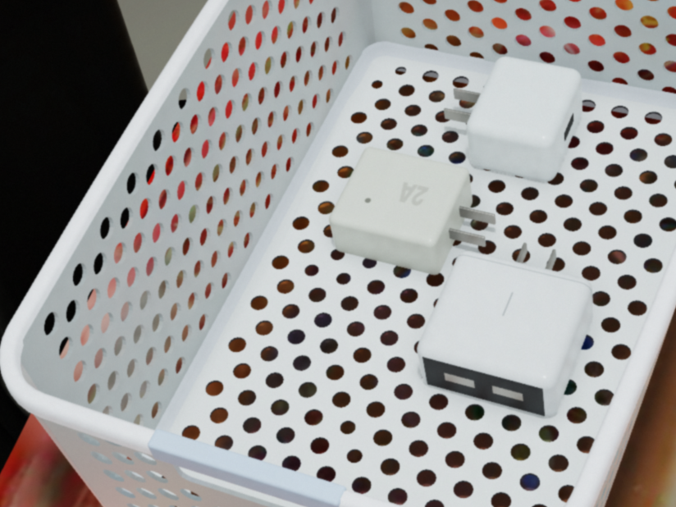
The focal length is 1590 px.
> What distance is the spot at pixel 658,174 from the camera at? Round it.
27 in
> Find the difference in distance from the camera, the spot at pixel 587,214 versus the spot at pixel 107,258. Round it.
4 in
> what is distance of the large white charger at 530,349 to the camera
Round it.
24 in
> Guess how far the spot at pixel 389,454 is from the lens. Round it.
25 in
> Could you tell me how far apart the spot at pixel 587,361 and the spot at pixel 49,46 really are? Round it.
14 in
